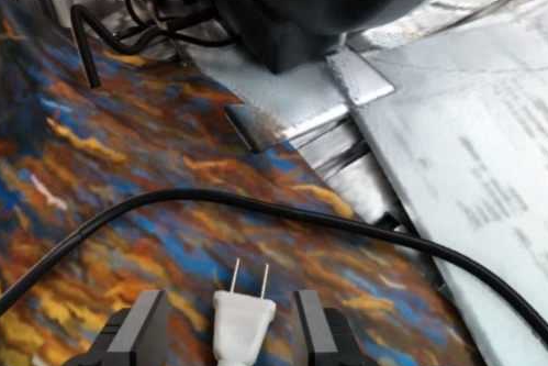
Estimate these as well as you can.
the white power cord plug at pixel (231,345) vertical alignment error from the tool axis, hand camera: Down 2.8 cm.
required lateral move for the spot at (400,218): Right.
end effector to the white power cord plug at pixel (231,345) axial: 4.4 cm.
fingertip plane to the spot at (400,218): 9.4 cm.
